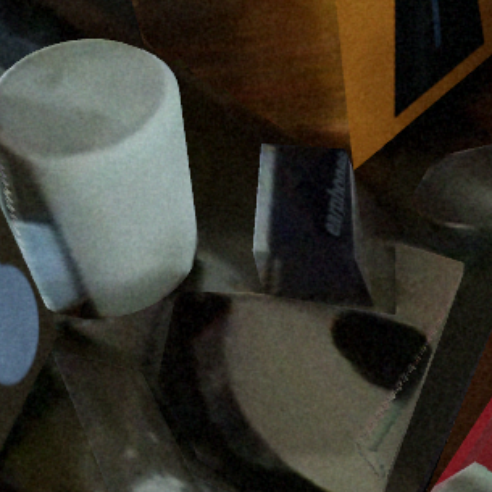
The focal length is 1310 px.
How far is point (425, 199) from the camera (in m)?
0.661
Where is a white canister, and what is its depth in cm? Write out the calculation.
Position in the image: (104, 204)
Opposite edges: (63, 42), (130, 312)
Span in pixels = sqrt((130 - 63)^2 + (312 - 42)^2) = 278 px
Actual span: about 13.0 cm
Distance = focal length * actual span / span in pixels = 1310 * 13.0 / 278 = 61.3 cm
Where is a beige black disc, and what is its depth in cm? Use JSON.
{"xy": [347, 410], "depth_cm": 55.4}
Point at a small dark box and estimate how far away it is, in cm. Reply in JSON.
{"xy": [320, 254], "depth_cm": 60.4}
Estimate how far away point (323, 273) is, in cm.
60.8
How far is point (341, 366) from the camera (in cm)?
57.2
